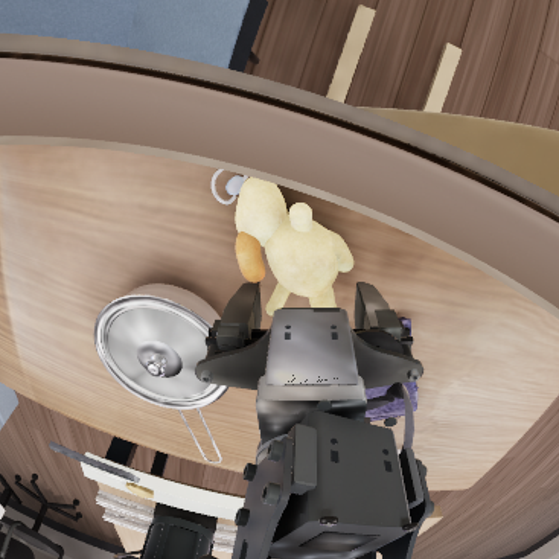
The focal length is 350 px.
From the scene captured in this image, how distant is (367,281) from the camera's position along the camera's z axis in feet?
0.728

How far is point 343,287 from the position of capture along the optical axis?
0.225 m

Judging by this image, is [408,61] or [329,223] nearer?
[329,223]

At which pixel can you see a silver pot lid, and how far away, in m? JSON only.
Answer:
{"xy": [139, 340], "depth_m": 0.215}

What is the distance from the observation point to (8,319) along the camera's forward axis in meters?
0.261

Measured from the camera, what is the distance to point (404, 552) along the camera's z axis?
7.0cm

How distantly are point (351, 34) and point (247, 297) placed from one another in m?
0.772

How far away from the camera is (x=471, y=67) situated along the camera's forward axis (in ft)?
2.231

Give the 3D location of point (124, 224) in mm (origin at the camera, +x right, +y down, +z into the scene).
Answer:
(-102, -34, 211)

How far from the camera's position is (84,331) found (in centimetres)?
25.7

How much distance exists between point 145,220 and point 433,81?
2.659 ft

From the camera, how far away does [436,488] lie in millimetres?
364

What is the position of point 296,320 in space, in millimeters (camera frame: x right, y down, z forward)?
(6, 15, 125)

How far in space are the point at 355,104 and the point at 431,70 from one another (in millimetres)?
222

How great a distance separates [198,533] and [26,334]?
0.323 metres

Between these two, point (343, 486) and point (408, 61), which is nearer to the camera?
point (343, 486)

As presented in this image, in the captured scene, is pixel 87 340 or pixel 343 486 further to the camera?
pixel 87 340

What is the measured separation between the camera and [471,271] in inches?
8.48
